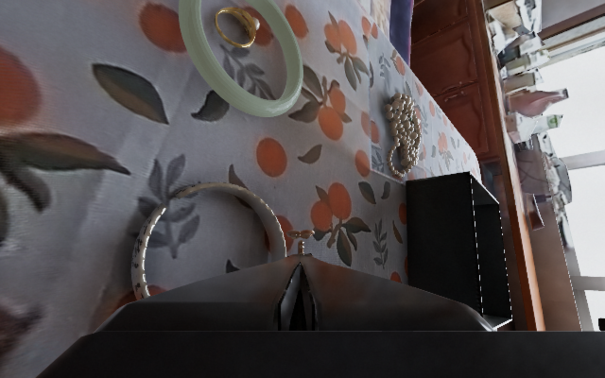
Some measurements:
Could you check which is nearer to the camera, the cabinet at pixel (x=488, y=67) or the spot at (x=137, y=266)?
The spot at (x=137, y=266), I think.
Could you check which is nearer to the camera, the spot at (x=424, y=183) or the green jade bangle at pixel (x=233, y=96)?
The green jade bangle at pixel (x=233, y=96), I think.
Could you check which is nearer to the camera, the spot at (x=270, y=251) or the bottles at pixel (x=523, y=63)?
The spot at (x=270, y=251), I think.
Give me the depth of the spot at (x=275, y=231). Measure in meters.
0.134 m or so.
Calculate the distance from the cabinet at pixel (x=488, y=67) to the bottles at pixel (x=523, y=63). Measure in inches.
I'd say 9.7 in.
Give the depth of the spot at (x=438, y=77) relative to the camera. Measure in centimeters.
Depth: 158.1 cm.
